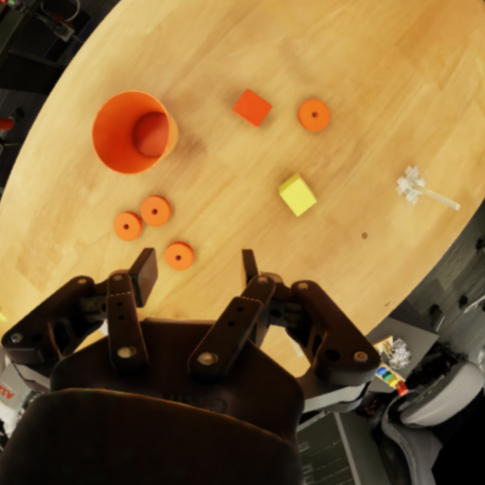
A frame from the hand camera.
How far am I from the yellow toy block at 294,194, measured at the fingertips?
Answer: Roughly 15.4 centimeters.
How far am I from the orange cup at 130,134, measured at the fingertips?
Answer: Roughly 19.3 centimeters.
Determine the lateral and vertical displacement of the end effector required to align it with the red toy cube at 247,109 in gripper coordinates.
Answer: 3.9 centimeters to the right, then 10.5 centimeters up.
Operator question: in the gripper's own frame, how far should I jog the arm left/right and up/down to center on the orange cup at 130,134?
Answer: 9.4 centimeters to the left, then 8.3 centimeters up.
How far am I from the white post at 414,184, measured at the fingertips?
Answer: Roughly 30.3 centimeters.
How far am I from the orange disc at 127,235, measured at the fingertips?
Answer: Roughly 18.1 centimeters.
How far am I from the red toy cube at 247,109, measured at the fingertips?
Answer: Roughly 16.5 centimeters.
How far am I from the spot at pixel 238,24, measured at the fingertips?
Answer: Roughly 27.0 centimeters.
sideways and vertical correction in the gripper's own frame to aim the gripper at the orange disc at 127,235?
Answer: 10.6 centimeters to the left, then 4.0 centimeters down.
